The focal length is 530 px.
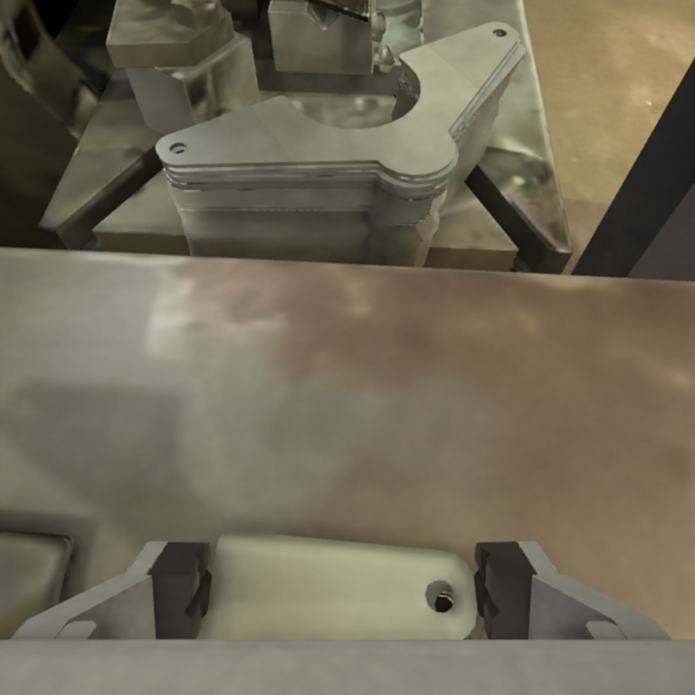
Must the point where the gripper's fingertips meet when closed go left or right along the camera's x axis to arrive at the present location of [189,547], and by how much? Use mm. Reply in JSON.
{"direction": "left", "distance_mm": 37}

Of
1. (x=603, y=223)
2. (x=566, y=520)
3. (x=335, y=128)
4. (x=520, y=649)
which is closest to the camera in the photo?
(x=520, y=649)

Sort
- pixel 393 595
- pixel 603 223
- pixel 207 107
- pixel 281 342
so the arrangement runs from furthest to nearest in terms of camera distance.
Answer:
pixel 603 223
pixel 207 107
pixel 281 342
pixel 393 595

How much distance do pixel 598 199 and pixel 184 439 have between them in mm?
1458

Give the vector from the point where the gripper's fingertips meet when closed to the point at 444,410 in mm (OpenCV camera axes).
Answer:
(39, -31, 69)

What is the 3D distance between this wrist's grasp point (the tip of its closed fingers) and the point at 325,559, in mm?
5

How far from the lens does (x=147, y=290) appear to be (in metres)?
0.235

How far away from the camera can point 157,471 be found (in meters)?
0.193

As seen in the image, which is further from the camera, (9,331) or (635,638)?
(9,331)

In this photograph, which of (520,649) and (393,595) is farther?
(393,595)

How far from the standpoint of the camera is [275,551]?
13.8 centimetres

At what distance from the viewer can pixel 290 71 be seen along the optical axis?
0.364 meters

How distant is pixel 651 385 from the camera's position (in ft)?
0.692

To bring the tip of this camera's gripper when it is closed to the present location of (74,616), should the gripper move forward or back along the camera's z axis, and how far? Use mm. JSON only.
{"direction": "back", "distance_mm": 36}

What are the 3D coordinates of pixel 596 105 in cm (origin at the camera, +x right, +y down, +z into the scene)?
(75.2, -73.0, 159.6)

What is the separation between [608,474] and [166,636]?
0.509 ft

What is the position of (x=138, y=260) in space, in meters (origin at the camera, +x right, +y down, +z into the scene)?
(-0.096, -0.040, 0.244)

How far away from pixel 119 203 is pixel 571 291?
28.0 centimetres

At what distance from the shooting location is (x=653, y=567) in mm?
176

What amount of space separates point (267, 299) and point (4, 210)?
12.21 inches

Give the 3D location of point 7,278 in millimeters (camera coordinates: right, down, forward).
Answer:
(-153, -31, 238)

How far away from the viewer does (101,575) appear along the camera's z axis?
0.175 metres

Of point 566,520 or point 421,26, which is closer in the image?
point 566,520

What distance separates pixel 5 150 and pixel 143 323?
23.9 cm

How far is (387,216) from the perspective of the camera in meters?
0.250

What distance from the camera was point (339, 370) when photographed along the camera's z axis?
21.4cm

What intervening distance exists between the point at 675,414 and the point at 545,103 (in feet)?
5.446
